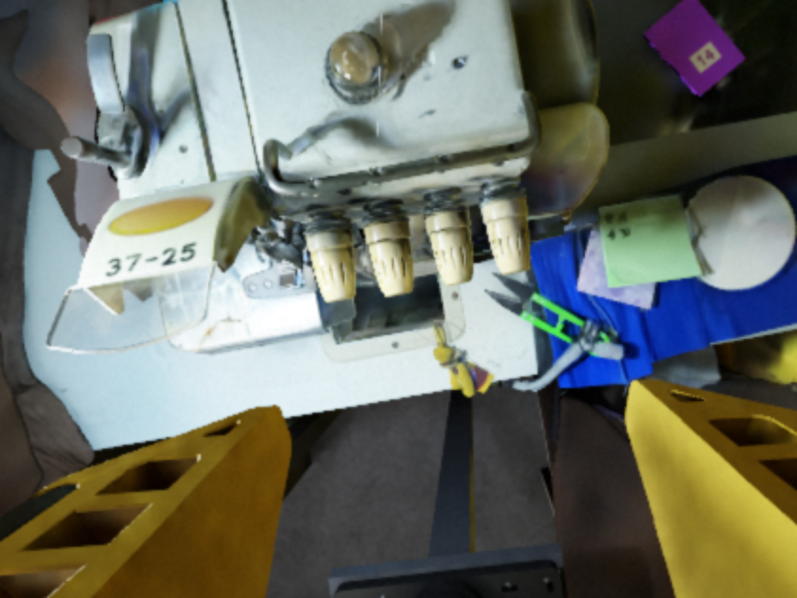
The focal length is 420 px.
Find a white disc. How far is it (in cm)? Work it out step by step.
Position in the image: (746, 211)
Opposite edges: (732, 176), (753, 287)
Size in the image = √((753 − 732)² + (287 − 176)²) = 113 px
Actual size ≈ 9.8 cm
Depth = focal length × actual size ÷ size in the image = 420 × 9.8 ÷ 113 = 36.4 cm
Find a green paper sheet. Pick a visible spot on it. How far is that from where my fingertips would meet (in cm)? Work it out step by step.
Where the fingertips would meet: at (457, 406), depth ≈ 9.6 cm
Green paper sheet: at (657, 239), depth ≈ 35.7 cm
Ahead = object depth − fingertip depth = 35.7 − 9.6 = 26.1 cm
Right of the fingertips ≈ 16.8 cm
Down from the fingertips ≈ -6.1 cm
Distance = √(ahead² + right² + down²) = √(26.1² + 16.8² + (-6.1)²) = 31.6 cm
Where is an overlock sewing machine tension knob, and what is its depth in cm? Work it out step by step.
Position in the image: (332, 250)
Opposite edges: (328, 228), (340, 300)
Size in the image = √((340 − 328)² + (300 − 228)²) = 73 px
Actual size ≈ 3.4 cm
Depth = focal length × actual size ÷ size in the image = 420 × 3.4 ÷ 73 = 19.6 cm
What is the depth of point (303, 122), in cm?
18.0
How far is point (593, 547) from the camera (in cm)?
49.1
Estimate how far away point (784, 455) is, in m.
0.06
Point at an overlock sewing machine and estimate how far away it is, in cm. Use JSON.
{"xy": [250, 127], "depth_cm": 18.3}
